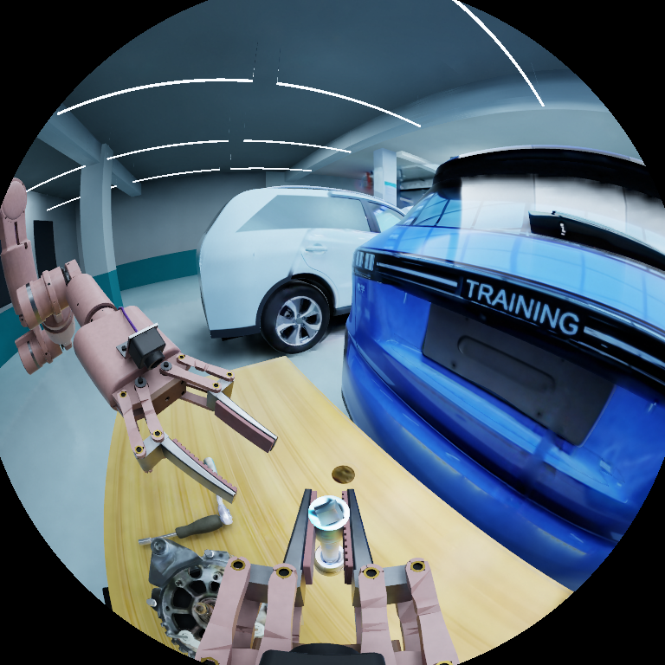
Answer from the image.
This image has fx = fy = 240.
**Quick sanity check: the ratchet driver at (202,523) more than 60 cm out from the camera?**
nope

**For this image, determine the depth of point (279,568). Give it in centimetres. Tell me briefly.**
Along the camera's viewing axis, point (279,568) is 6.1 cm out.

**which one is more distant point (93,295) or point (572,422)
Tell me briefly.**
Between point (93,295) and point (572,422), the object deeper in the scene is point (572,422).

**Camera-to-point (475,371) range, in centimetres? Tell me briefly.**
From the viewpoint of this photo, point (475,371) is 45.3 cm away.

